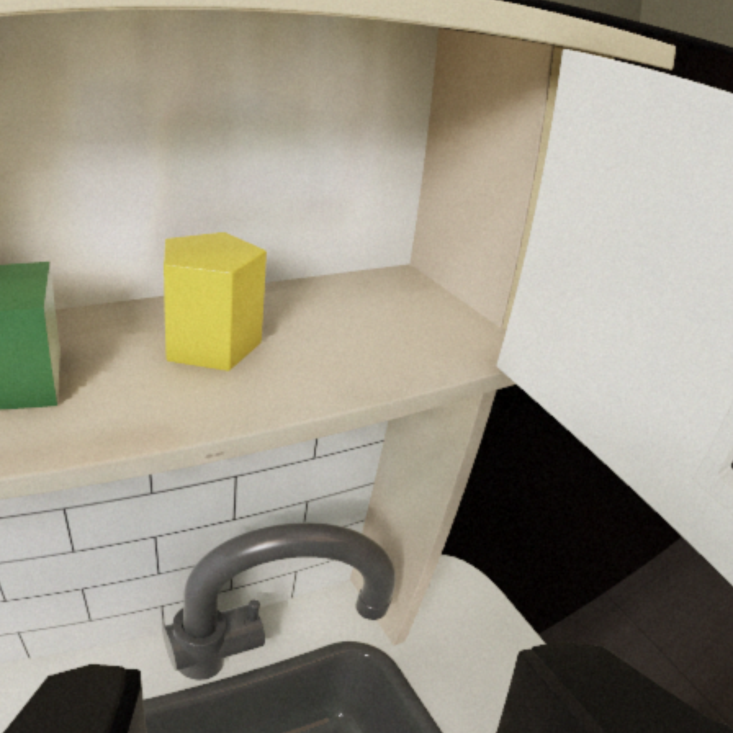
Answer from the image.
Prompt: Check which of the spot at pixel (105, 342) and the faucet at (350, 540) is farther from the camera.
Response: The faucet at (350, 540)

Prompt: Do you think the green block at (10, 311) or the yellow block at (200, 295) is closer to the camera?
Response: The green block

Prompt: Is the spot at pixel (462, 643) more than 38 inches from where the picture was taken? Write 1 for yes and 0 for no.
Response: 0

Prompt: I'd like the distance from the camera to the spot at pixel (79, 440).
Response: 6.8 inches

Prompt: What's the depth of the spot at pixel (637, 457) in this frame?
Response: 7.4 inches

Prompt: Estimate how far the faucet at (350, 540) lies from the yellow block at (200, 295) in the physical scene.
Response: 7.0 inches

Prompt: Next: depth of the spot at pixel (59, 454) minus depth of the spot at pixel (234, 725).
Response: -8.3 inches

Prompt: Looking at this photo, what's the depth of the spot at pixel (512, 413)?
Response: 64.8 inches

